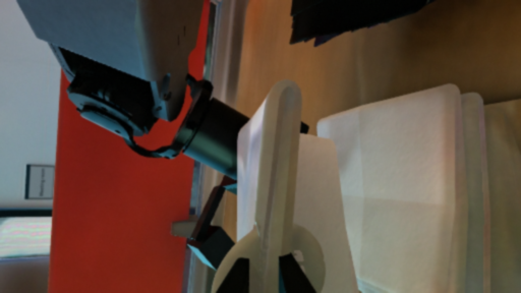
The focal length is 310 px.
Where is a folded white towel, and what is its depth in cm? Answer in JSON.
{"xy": [477, 140], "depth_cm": 19.4}
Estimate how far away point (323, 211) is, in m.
0.200
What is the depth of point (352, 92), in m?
0.363
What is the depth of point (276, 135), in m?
0.102
